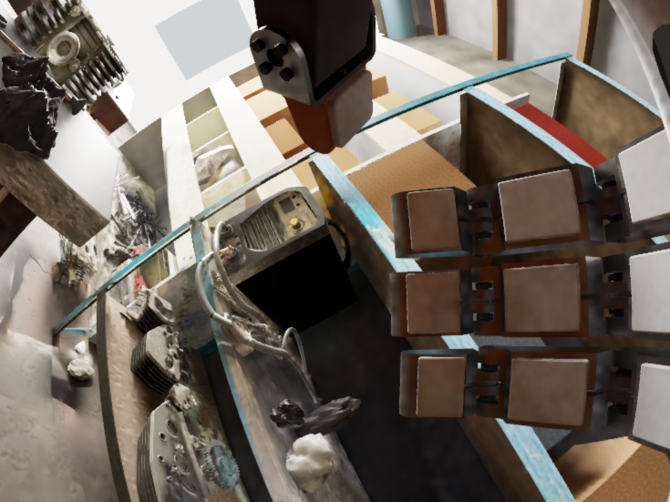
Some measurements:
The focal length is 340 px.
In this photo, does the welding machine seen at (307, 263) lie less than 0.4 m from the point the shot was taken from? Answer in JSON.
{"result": false}
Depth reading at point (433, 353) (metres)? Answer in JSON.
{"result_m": 0.135}
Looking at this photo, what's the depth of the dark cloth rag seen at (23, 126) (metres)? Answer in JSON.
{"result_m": 0.176}
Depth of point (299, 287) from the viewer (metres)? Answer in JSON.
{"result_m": 0.799}
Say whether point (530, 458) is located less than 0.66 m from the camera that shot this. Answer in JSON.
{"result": true}
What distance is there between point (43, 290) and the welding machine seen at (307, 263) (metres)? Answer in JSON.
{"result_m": 0.835}
